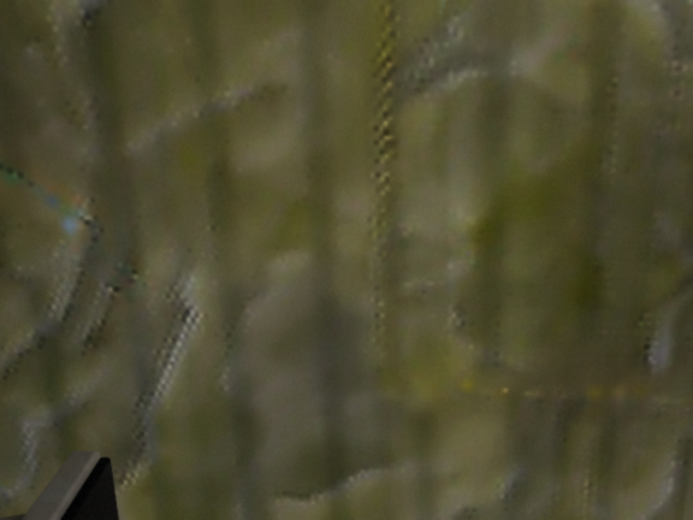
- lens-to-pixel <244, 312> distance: 11.7 inches
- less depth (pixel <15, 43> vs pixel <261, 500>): Pixel <15, 43>
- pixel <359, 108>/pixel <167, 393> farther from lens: Pixel <167, 393>
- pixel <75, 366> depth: 12.2 inches
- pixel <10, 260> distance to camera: 11.7 inches
